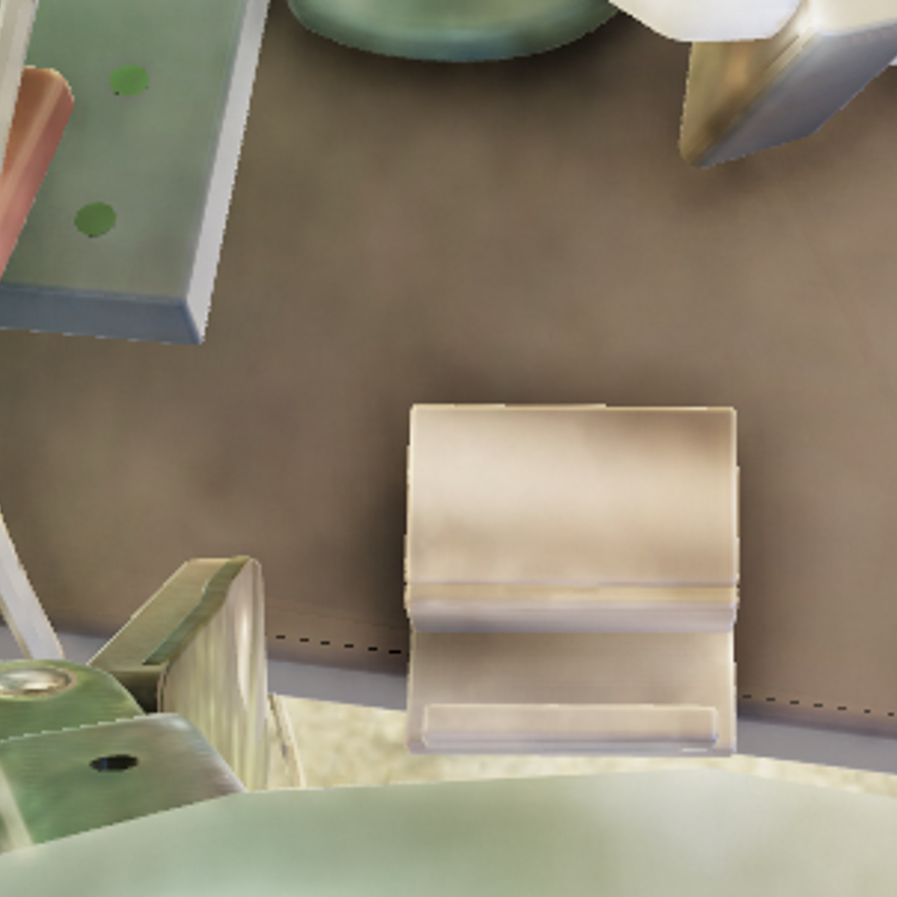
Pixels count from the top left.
Grasp planning: width of the metal bracket near (628, 625)?
About 0.042 m, judging by the image.
The metal bracket near (628, 625) is how far from the camera?
Maybe 0.223 m.
